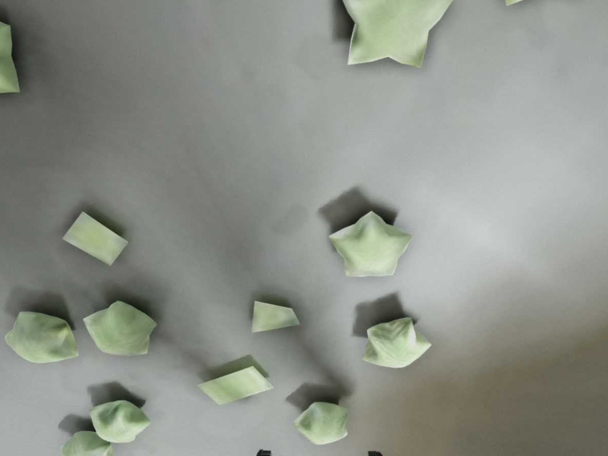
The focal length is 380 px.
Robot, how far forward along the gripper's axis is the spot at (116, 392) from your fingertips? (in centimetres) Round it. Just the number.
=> 1
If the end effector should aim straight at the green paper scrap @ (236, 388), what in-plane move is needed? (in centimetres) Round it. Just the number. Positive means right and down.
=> (-2, -1)
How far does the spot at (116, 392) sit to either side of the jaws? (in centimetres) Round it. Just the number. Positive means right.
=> -6
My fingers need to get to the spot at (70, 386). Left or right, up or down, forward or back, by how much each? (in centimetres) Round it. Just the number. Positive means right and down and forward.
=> (-7, -1, 1)
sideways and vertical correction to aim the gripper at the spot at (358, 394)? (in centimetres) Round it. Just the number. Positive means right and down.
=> (1, -1)
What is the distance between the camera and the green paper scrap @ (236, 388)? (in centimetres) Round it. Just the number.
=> 10
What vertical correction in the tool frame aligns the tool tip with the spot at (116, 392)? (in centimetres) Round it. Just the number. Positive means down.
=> -1
